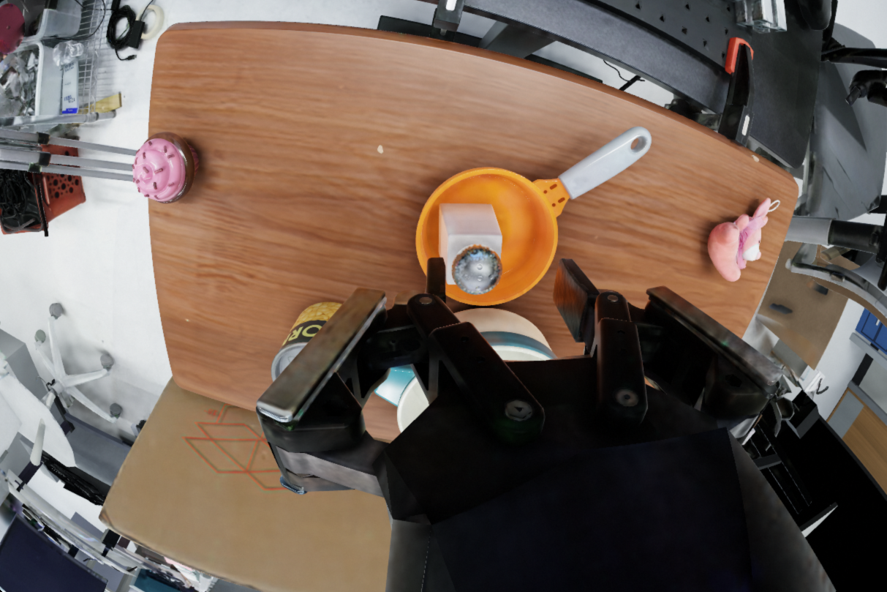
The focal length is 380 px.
In the tool frame, the up-or-down offset from the tool line to the orange pot near column 525, row 207 is 1.0 centimetres up.
Seen from the wrist camera, the orange pot near column 525, row 207 is offset from the fingertips by 3.1 centimetres right.
Counting only the direction the gripper points, the orange pot near column 525, row 207 is ahead of the jaw tips by 8.5 centimetres.
Along the tool axis, the white block near column 473, row 273 sits beyond the tool tip by 0.5 centimetres.
Measured along the approach axis, the fingertips are short of pixel column 426, row 156 by 8.9 centimetres.
Relative to my fingers, pixel column 788, row 107 is on my right.
The horizontal offset in the image from the tool tip to the white block near column 473, row 273 is 1.2 centimetres left.
From the hand's current position, pixel column 426, row 156 is to the left.
